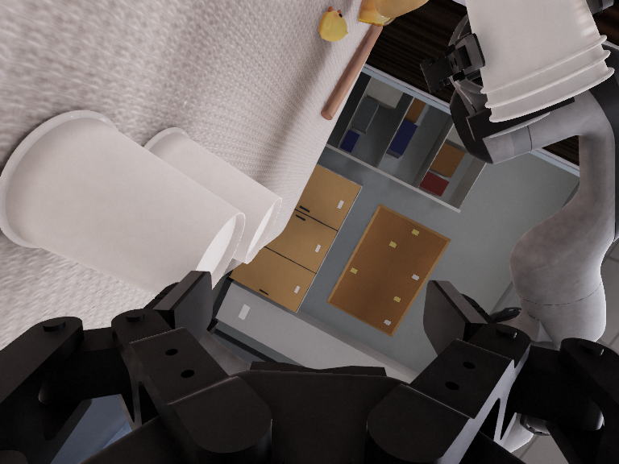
- how far away is the white cup at (550, 99) from the camera in this shot
I need it in inches. Roughly is fine. Number only.
= 9
- The brown wooden rolling pin at (328, 113) — depth in inches? Roughly is fine. Number only.
= 27
- Is the small yellow toy chick at (331, 31) more distant from the camera than 39 inches?
= no
